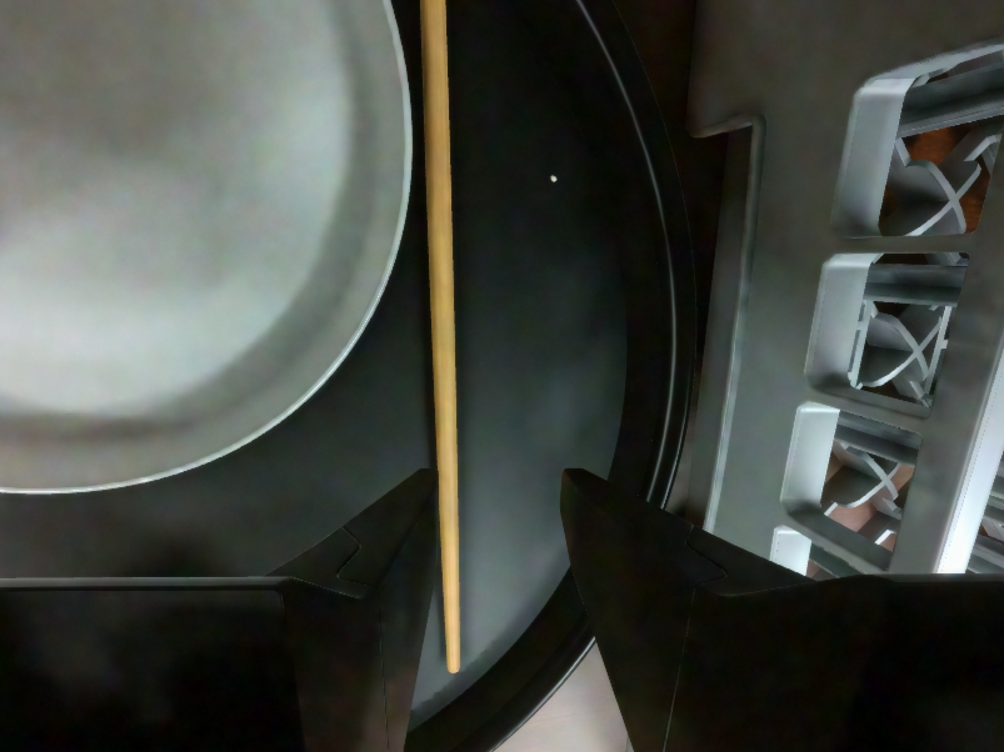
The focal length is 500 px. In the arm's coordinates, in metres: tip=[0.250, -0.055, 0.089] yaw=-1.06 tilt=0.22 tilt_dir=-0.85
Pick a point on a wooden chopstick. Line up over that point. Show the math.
Wooden chopstick: pixel (448, 400)
Where the gripper would land: (444, 408)
Gap right in the image: about 0.001 m
Gap up in the image: about 0.003 m
Image right, in the arm's axes = (cos(yaw), sin(yaw)) = (cos(-1.06), sin(-1.06)) = (0.489, -0.872)
Image up, in the arm's axes = (-sin(yaw), cos(yaw)) = (0.872, 0.489)
Move = gap right * image right + gap up * image up = 0.001 * (0.489, -0.872) + 0.003 * (0.872, 0.489) = (0.003, 0.001) m
New position = tip + move = (0.250, -0.055) + (0.003, 0.001) = (0.253, -0.054) m
Distance to move = sqrt(0.003^2 + 0.001^2) = 0.003 m
Lined up to begin with (within 0.02 m)? 0.003 < 0.02, so yes
